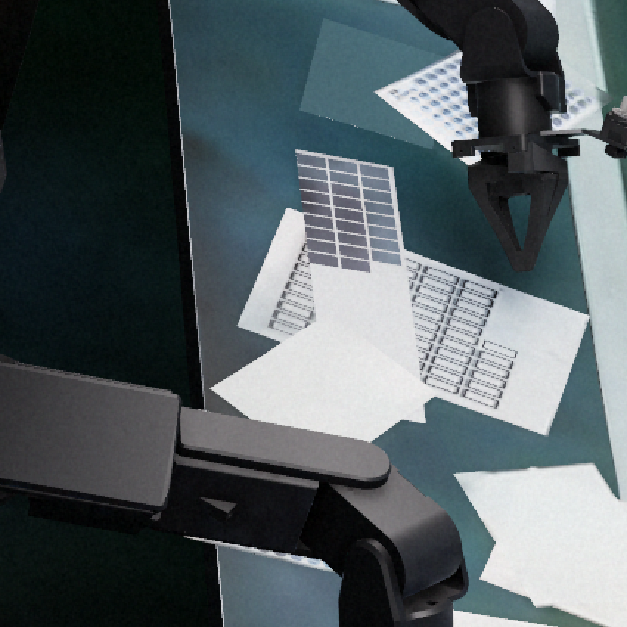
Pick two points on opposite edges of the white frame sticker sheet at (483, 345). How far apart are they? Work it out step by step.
True size: about 12.6 cm
Endpoints: (413, 320), (567, 376)
Apparent size = sqrt((567 - 413)^2 + (376 - 320)^2) = 164 px
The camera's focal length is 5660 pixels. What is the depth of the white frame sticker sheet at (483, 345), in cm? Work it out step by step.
Distance = focal length * true size / apparent size = 5660 * 12.6 / 164 = 434.9 cm
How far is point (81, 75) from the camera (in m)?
5.778
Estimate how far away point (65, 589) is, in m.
5.150
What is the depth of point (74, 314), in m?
5.468
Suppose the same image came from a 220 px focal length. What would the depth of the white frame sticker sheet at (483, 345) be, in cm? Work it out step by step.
Distance = focal length * true size / apparent size = 220 * 12.6 / 164 = 16.9 cm
